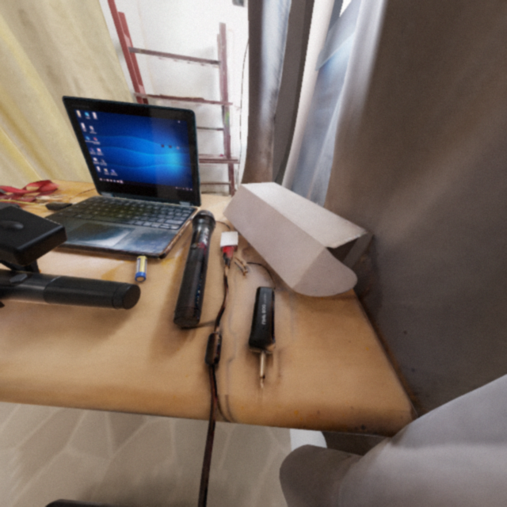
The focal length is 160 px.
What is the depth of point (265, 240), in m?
0.28
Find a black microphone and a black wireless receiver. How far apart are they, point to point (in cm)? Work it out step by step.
Black microphone: pixel (33, 283), depth ≈ 17.9 cm
Black wireless receiver: pixel (264, 304), depth ≈ 21.0 cm
Offset in the image plane ≈ 27.1 cm
Depth offset = 21.0 - 17.9 = 3.1 cm
Total distance = √(offset in the image plane² + depth offset²) = √(27.1² + 3.1²) = 27.3 cm
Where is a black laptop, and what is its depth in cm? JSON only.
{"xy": [150, 215], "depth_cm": 37.5}
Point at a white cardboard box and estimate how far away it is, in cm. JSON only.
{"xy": [310, 238], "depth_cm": 21.9}
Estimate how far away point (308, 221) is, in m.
0.25
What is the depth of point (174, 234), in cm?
32.7
